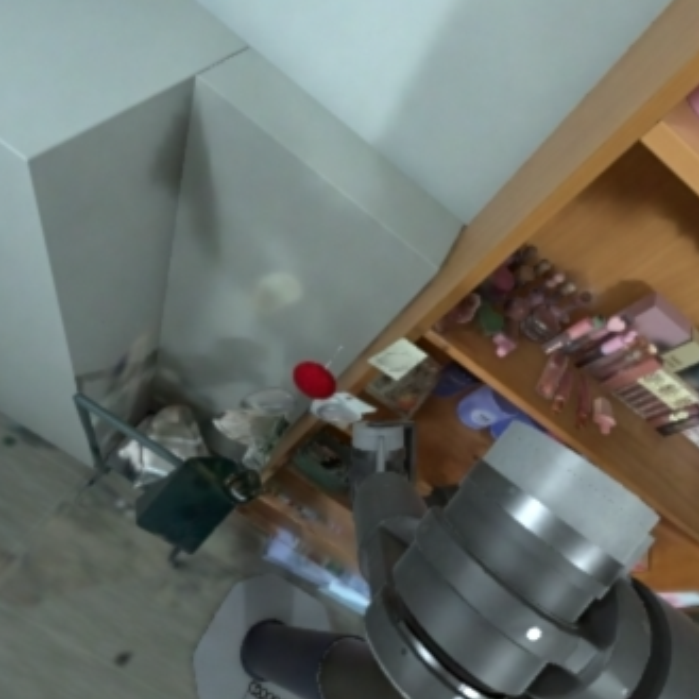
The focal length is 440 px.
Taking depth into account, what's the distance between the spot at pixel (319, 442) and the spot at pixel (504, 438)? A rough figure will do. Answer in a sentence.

Measured in 3D, the distance from the spot at pixel (319, 442) to the spot at pixel (504, 438) is 1.05m.

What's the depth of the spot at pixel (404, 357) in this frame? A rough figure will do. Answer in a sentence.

The spot at pixel (404, 357) appears at a camera distance of 0.73m.

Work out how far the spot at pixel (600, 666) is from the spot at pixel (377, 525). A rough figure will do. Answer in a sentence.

The spot at pixel (377, 525) lies at a distance from the spot at pixel (600, 666) of about 0.19m.

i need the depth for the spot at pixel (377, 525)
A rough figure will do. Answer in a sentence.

The spot at pixel (377, 525) lies at roughly 0.37m from the camera.

